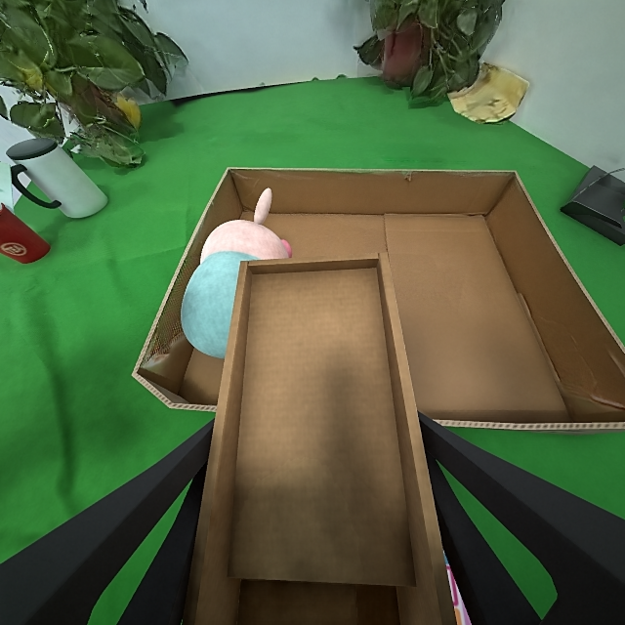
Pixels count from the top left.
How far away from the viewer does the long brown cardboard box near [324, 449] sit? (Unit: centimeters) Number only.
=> 9.3
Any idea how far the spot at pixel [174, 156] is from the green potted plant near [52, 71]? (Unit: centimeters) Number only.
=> 24.2
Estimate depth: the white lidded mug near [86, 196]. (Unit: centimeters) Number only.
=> 43.1
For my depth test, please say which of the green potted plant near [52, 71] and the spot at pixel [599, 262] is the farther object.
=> green potted plant near [52, 71]
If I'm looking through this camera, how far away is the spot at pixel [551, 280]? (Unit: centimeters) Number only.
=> 26.0
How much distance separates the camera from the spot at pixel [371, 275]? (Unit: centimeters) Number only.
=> 11.7
